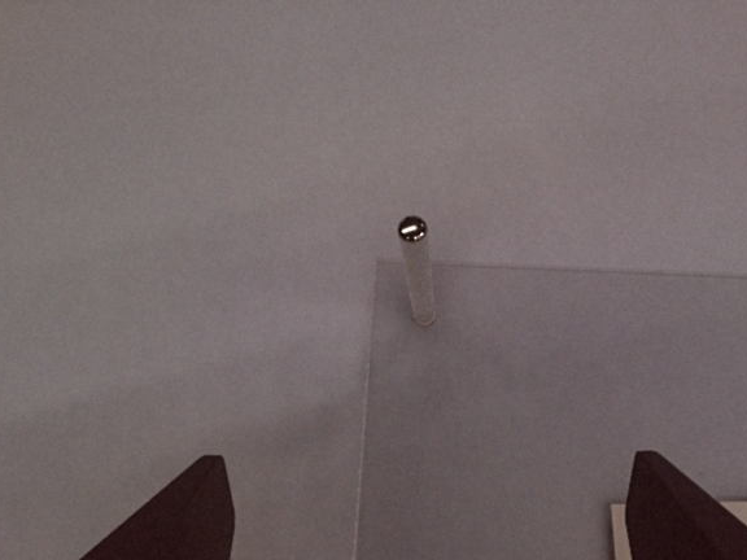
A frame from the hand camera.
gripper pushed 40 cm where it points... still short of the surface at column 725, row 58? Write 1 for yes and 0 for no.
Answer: 0
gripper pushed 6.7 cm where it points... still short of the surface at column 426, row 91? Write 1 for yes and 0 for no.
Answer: 1
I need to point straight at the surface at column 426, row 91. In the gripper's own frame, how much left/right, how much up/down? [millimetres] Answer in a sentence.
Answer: In the gripper's own frame, pointing the fingers straight at the surface at column 426, row 91 calls for a shift of 1 mm to the left and 15 mm up.
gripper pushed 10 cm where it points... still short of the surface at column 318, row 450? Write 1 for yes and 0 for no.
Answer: 0
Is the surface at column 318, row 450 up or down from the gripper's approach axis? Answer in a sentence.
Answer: For pointing at the surface at column 318, row 450, the required vertical shift in the gripper frame is down.
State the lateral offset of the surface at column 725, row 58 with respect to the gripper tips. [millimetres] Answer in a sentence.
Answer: The off-center distance of the surface at column 725, row 58 from the gripper centerline is 95 mm to the right.
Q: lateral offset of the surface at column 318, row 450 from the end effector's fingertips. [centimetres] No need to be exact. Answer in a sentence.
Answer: The side-to-side move that centers the gripper on the surface at column 318, row 450 is 3 cm to the left.
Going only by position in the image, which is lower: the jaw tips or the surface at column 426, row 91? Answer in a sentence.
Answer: The jaw tips are lower in the image.
